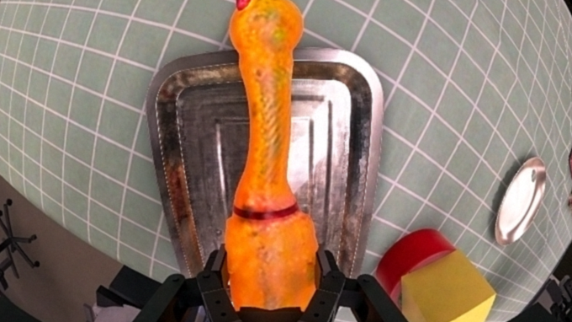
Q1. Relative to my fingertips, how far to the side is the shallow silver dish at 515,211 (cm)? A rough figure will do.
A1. right: 36 centimetres

